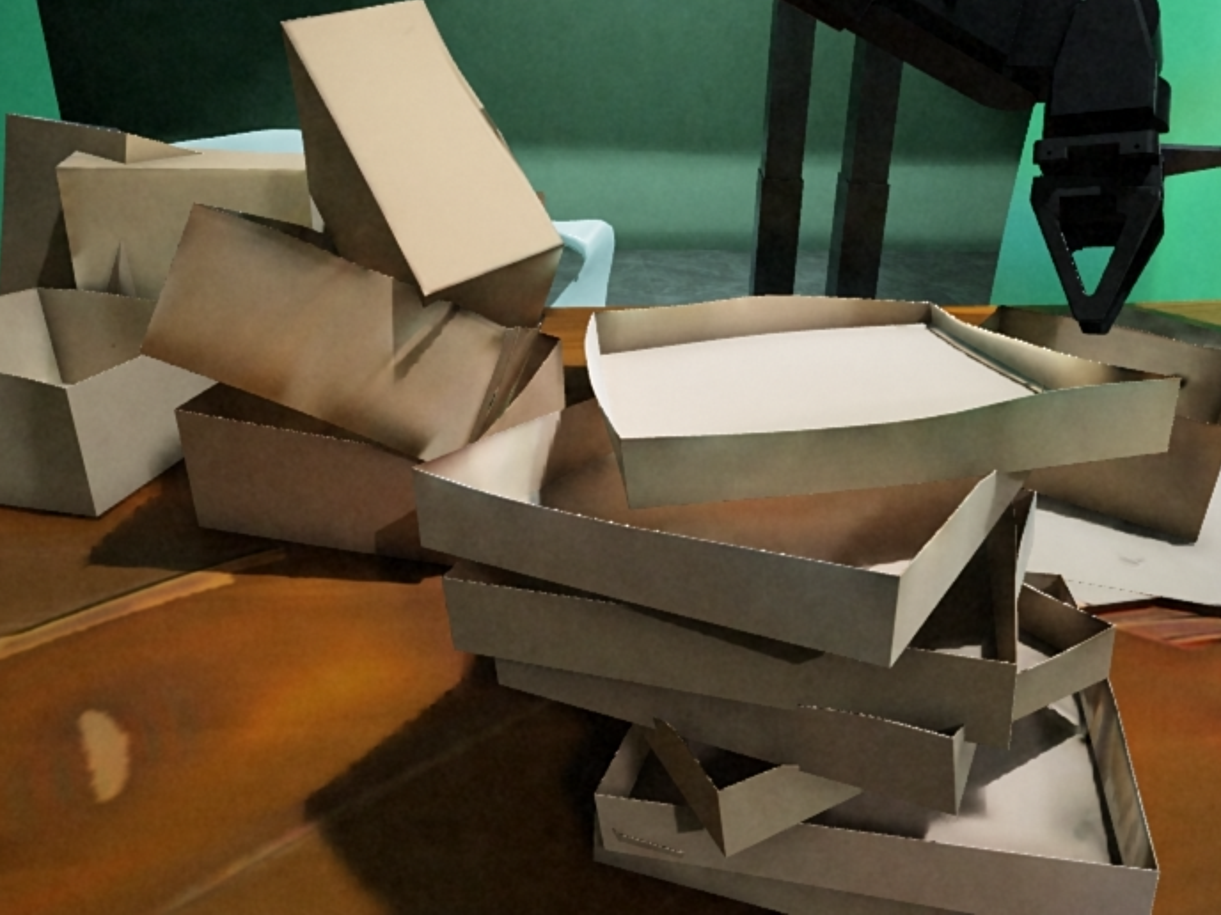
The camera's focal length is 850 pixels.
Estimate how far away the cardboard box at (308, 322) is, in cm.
38.3
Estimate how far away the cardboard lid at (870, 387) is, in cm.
27.0
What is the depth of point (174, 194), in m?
0.572
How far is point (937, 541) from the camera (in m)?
0.192
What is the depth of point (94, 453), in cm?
43.9
